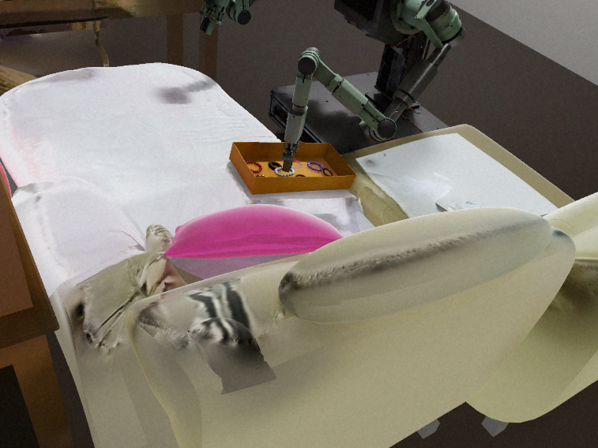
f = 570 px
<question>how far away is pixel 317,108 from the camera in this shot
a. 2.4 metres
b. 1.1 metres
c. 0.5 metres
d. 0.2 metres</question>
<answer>a</answer>
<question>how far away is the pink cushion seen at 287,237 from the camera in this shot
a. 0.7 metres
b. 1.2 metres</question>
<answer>b</answer>
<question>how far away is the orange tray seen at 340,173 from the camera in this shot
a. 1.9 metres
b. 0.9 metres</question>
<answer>a</answer>
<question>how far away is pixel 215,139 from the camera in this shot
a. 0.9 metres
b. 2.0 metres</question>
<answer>b</answer>
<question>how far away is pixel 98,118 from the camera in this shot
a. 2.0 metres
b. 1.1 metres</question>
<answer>a</answer>
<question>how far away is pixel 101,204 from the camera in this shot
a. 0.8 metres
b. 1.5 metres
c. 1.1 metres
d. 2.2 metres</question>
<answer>b</answer>
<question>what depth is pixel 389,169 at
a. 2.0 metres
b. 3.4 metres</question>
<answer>a</answer>
